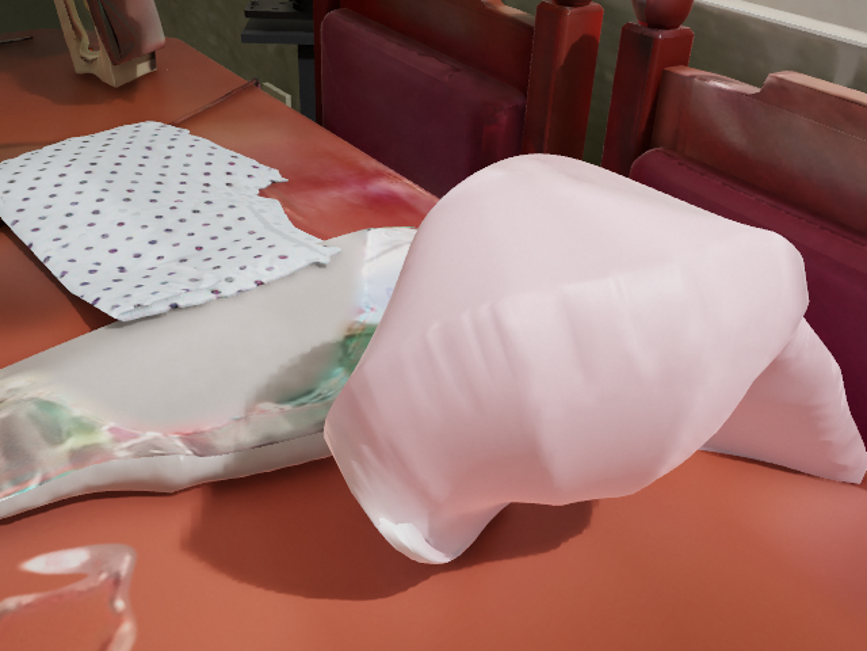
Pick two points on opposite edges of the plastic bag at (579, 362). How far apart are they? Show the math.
Actual span ≈ 16.4 cm
Edges: (539, 153), (605, 497)
Apparent span = √((605 - 539)² + (497 - 153)²) = 350 px
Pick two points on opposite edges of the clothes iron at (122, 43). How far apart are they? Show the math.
Actual span ≈ 11.8 cm
Edges: (66, 43), (166, 43)
Apparent span = 166 - 66 = 100 px
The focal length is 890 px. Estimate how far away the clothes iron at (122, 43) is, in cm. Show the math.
Distance from the camera = focal length · actual span / apparent span = 890 · 11.8 / 100 = 105.0 cm
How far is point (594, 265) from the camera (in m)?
0.35
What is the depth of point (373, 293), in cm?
63.9
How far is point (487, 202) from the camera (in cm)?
39.5
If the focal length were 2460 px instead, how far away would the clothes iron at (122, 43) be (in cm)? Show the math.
Distance from the camera = focal length · actual span / apparent span = 2460 · 11.8 / 100 = 290.3 cm
